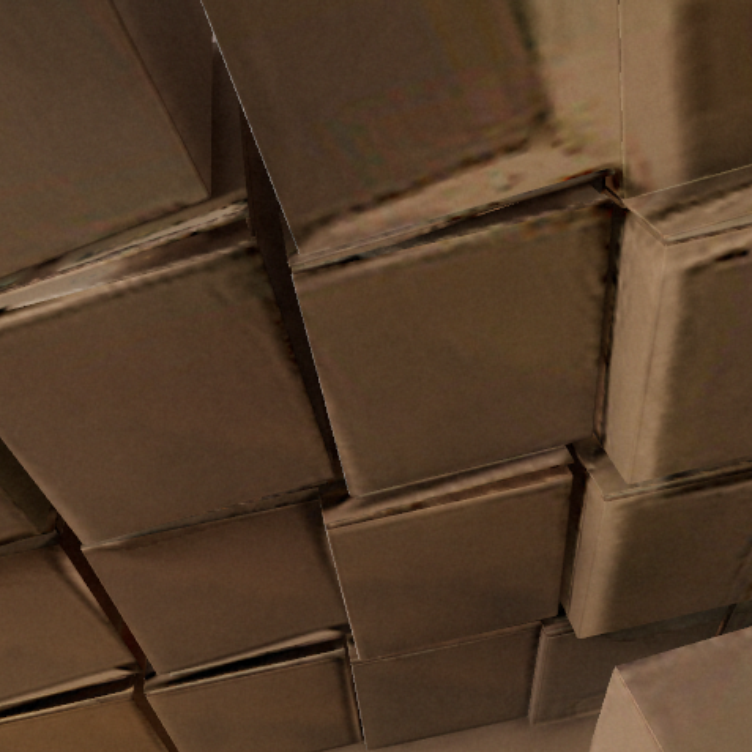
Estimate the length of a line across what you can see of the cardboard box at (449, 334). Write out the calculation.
True span ≈ 9.0 cm
Edge pixels: (310, 349), (603, 319)
Span in the image = √((603 − 310)² + (349 − 319)²) = 295 px
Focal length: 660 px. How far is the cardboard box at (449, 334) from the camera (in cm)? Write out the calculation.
Distance from the camera = focal length × true span ÷ span in the image = 660 × 9.0 ÷ 295 = 20.1 cm
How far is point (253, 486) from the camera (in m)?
0.22
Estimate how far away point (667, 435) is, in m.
0.21
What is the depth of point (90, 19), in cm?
13.6
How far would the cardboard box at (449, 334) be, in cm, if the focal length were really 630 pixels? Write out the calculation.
Distance from the camera = focal length × true span ÷ span in the image = 630 × 9.0 ÷ 295 = 19.2 cm
